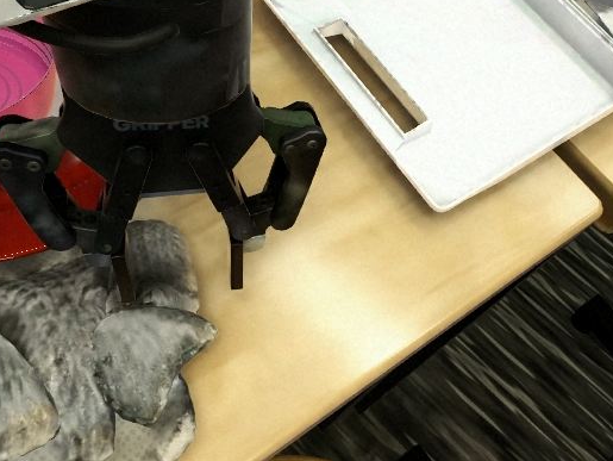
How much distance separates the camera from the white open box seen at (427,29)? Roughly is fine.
18 inches.

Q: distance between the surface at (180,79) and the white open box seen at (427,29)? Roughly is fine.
13 inches.

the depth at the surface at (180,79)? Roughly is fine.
8 inches.

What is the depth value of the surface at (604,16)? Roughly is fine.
18 inches.

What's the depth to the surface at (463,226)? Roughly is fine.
15 inches.

